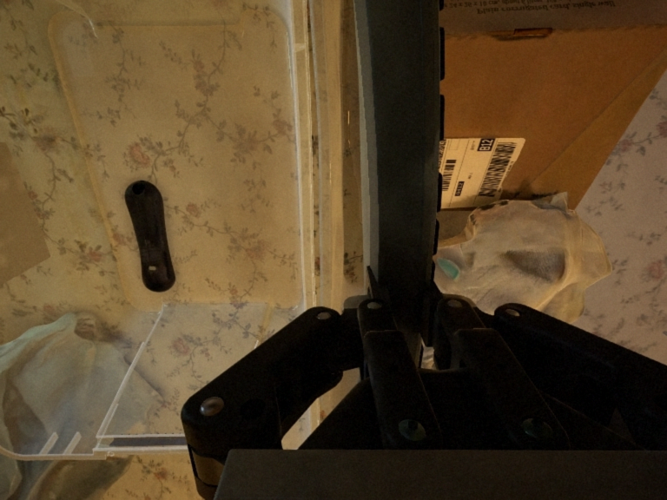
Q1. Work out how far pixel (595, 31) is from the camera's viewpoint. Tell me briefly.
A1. The distance between the lens and pixel (595, 31) is 30.1 cm.

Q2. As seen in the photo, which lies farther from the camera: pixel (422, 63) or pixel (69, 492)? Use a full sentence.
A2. When pixel (422, 63) and pixel (69, 492) are compared by camera distance, the farther is pixel (69, 492).

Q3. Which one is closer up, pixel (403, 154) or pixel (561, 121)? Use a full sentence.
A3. In this photo, of pixel (403, 154) and pixel (561, 121), the one closer to the camera is pixel (403, 154).

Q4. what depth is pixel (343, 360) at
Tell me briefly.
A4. Pixel (343, 360) lies at roughly 12.0 cm from the camera.

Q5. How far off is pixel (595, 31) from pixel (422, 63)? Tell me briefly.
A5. The distance separating pixel (422, 63) and pixel (595, 31) is roughly 31.1 cm.

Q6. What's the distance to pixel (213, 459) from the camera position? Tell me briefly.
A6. The camera sees pixel (213, 459) at a depth of 7.9 cm.

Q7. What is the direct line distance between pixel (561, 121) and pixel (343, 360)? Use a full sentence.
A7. Pixel (343, 360) lies at a distance from pixel (561, 121) of about 37.9 cm.

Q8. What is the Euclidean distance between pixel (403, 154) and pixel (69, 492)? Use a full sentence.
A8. A string stretched from pixel (403, 154) to pixel (69, 492) would measure 66.0 cm.

